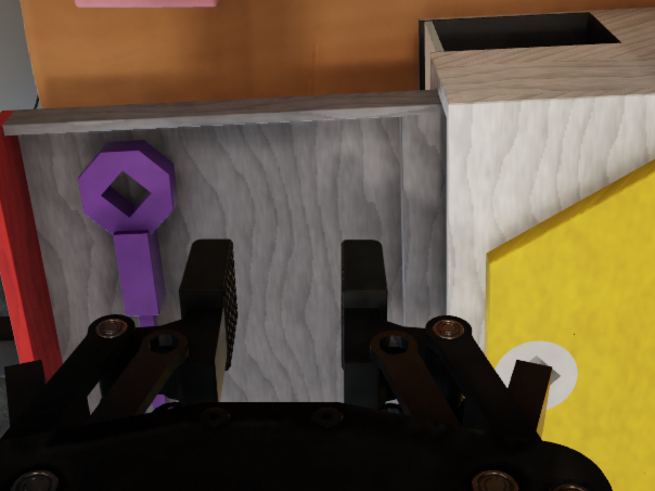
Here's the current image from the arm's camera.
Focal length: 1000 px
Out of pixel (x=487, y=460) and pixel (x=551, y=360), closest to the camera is pixel (x=487, y=460).
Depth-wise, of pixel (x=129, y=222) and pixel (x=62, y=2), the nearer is pixel (x=129, y=222).
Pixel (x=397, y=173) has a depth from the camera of 0.260 m.
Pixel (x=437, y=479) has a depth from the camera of 0.131 m.
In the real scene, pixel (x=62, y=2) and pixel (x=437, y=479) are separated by 0.216 m, point to point.
